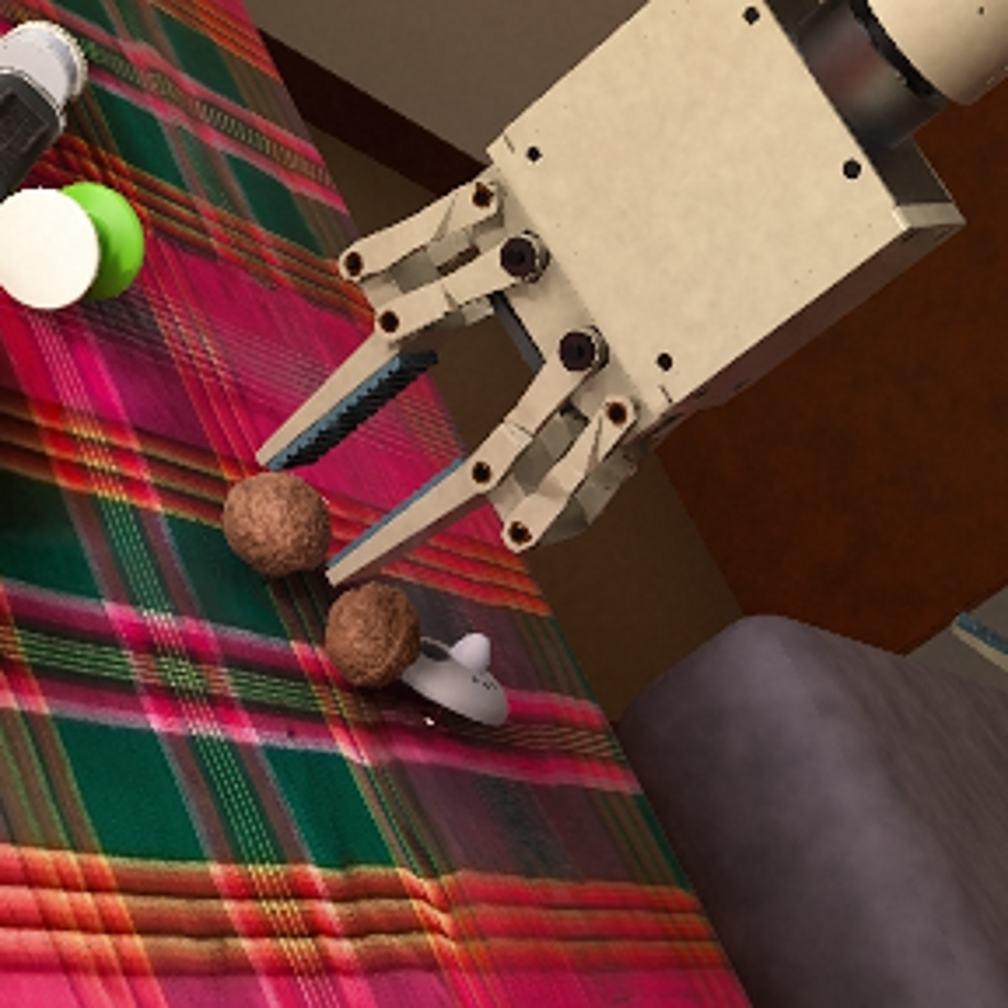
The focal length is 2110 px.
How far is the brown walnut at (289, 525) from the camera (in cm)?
60.6
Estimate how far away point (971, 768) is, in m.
2.068
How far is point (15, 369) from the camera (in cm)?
58.8
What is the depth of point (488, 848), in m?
0.643
